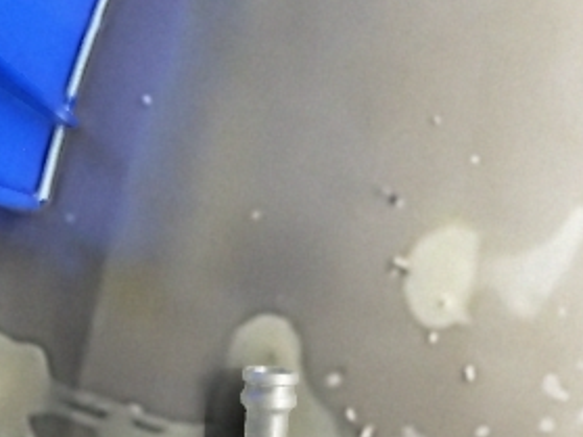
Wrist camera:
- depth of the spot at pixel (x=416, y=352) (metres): 0.148
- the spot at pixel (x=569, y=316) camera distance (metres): 0.150
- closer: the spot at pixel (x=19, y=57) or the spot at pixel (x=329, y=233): spot at pixel (x=19, y=57)
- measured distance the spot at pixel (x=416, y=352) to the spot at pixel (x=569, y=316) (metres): 0.050
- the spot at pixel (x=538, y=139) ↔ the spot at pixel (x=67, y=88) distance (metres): 0.145
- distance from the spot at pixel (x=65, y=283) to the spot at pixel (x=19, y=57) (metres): 0.066
